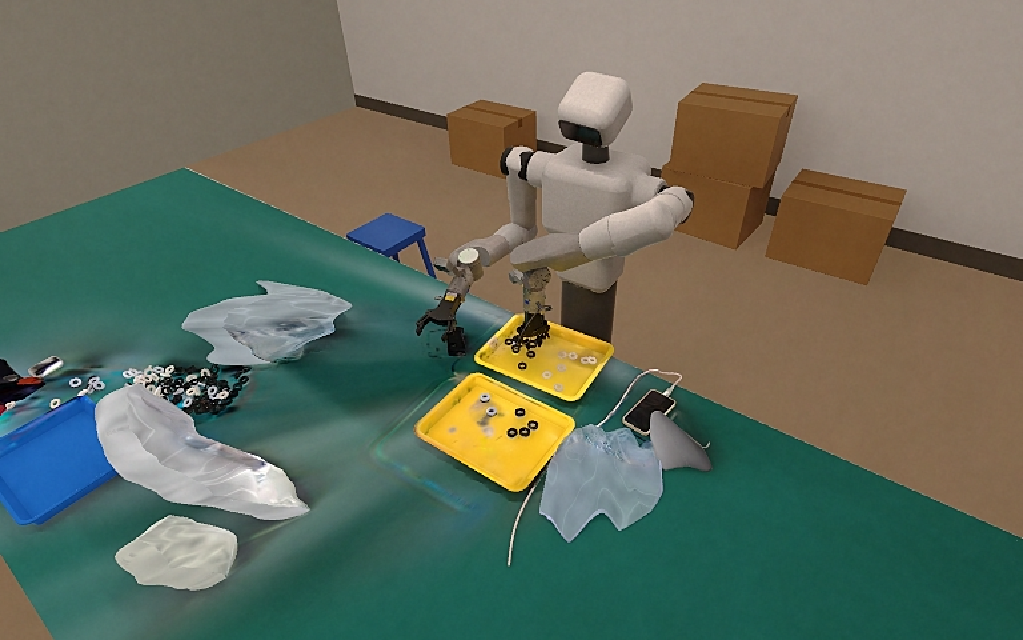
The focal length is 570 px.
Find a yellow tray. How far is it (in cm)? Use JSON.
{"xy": [508, 364], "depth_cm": 163.2}
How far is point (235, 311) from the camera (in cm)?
164.8
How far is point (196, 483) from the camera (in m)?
1.173
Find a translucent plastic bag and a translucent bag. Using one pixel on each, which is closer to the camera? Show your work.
Translucent plastic bag: pixel (614, 484), depth ≈ 128.5 cm
Translucent bag: pixel (273, 324), depth ≈ 165.8 cm
Depths: 128.5 < 165.8
Closer: translucent plastic bag
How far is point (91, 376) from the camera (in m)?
1.608
